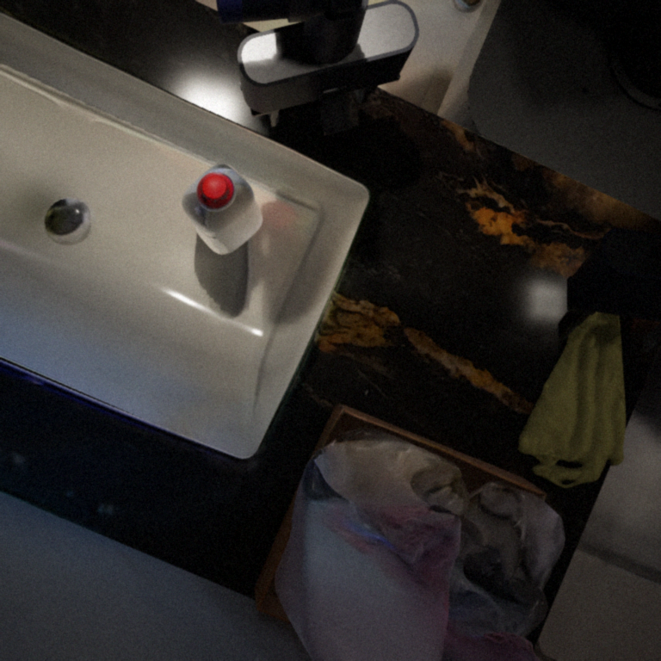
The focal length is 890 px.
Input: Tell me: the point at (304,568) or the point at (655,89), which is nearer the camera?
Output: point at (304,568)
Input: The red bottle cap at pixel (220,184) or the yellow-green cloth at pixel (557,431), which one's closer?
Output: red bottle cap
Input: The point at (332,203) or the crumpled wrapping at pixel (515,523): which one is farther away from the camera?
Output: point at (332,203)
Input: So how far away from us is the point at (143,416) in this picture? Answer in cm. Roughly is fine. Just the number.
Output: 98
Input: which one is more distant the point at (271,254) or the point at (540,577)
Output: point at (271,254)
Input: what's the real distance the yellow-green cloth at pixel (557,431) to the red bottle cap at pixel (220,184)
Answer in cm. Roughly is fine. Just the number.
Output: 46
